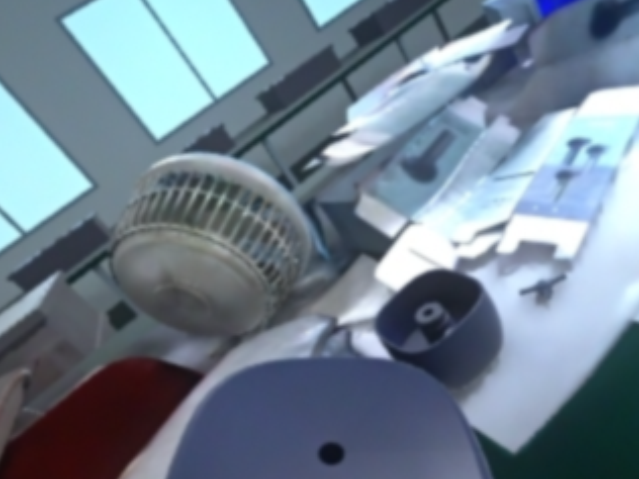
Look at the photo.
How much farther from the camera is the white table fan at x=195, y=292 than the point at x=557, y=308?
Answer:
Approx. 5.9 in.
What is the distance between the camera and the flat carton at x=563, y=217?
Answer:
Approx. 15.8 in.
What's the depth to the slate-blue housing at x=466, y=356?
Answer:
Approx. 12.4 in.
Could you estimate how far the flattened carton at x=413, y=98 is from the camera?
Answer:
Approx. 23.8 in.
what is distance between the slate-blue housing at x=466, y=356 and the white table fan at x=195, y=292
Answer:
Approx. 11.9 in.
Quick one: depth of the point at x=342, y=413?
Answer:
Approx. 4.5 in.
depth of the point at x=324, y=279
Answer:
Approx. 23.5 in.
